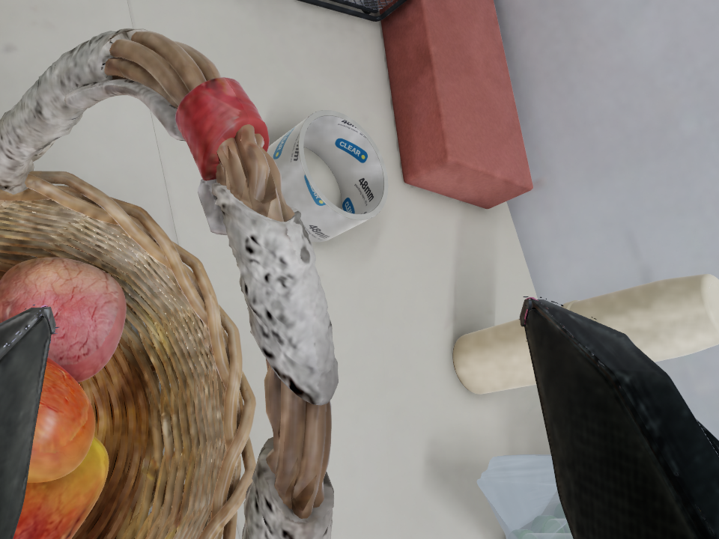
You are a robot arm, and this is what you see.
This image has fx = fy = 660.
tool tip to the clear tape roll at 356,151 (centimeters): 41.7
fingertip approach offset of the spot at 174,57 (centimeters): 5.9
fingertips → the spot at 70,234 (centimeters): 23.1
